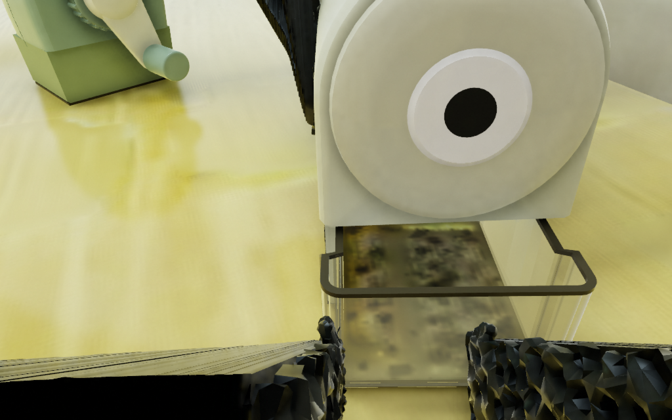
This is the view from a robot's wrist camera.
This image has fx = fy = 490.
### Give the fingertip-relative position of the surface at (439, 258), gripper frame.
For the jaws to reach the surface at (439, 258), they need to travel 1.6 cm right, 0.9 cm up and 4.7 cm forward.

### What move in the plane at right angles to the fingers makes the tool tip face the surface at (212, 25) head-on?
The planar move that aligns the end effector with the surface at (212, 25) is 10.1 cm left and 12.4 cm up.

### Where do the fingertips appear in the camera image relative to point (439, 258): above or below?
The fingertips appear below point (439, 258) in the camera image.

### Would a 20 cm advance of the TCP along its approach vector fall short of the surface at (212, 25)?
Yes

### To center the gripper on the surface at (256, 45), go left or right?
To center on the surface at (256, 45), the arm must translate left.

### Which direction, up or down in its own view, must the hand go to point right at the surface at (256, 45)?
In the gripper's camera frame, the direction toward the surface at (256, 45) is up.

